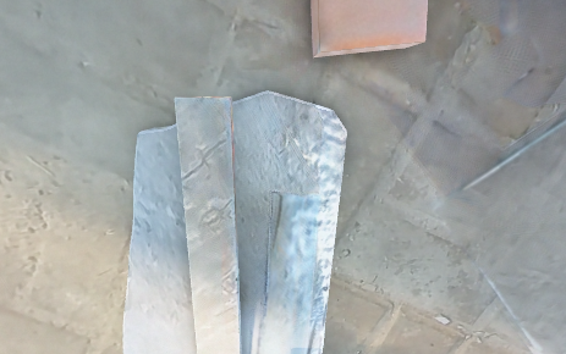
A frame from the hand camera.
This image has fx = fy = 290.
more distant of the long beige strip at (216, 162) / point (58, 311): Point (58, 311)
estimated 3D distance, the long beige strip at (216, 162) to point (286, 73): 12.5 cm
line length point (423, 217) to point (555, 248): 16.1 cm
